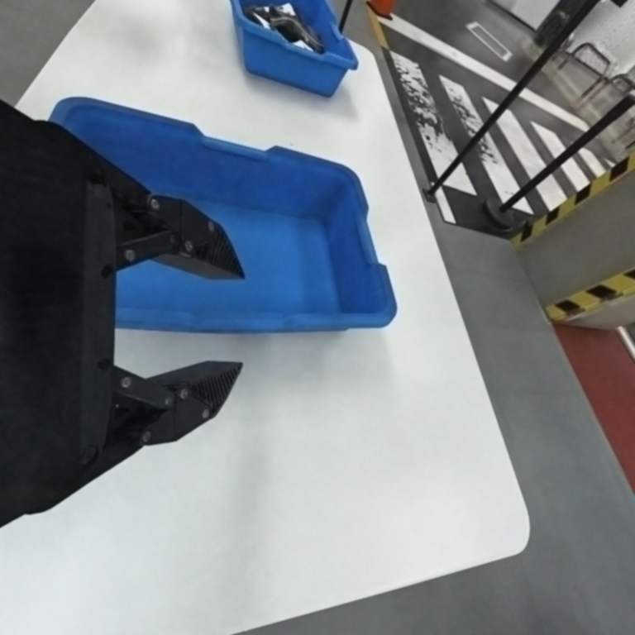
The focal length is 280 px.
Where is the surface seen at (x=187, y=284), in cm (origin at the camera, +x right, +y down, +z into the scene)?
(-14.1, -3.5, 30.2)

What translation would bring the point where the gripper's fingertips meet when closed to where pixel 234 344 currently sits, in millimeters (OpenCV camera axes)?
(-25, 26, 96)

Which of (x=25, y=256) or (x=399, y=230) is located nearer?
(x=25, y=256)

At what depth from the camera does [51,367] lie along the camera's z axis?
0.196ft

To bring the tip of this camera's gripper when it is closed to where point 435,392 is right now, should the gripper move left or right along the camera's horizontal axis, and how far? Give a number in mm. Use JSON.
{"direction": "right", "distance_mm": 214}

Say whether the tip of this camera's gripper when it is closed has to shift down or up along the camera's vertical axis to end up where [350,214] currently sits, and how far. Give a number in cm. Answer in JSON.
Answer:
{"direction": "up", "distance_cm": 13.8}

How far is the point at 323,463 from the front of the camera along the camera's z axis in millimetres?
273

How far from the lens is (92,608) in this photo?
0.183 meters

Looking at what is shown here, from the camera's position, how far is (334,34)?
60.5 cm

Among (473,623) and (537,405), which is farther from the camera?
(537,405)

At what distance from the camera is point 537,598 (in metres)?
1.069

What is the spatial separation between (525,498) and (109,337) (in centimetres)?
172.5

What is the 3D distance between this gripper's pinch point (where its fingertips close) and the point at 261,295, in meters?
0.134

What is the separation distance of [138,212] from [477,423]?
0.416 m

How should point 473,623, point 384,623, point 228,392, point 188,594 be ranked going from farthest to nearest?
point 473,623, point 384,623, point 188,594, point 228,392

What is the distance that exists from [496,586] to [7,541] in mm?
1482

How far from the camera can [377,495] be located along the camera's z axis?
278mm

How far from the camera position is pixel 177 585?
201 millimetres

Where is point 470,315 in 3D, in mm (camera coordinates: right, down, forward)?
(915, -12, 1667)

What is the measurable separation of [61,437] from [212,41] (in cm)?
75.8

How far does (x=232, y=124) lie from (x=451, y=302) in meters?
0.459

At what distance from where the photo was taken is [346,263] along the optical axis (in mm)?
362

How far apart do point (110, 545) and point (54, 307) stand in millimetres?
232

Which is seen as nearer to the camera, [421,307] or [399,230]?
[421,307]

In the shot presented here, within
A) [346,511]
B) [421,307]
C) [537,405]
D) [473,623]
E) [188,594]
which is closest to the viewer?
[188,594]

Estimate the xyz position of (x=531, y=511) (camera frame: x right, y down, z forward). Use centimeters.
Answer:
(93.8, 85.1, 122.6)

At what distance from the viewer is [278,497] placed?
247 mm
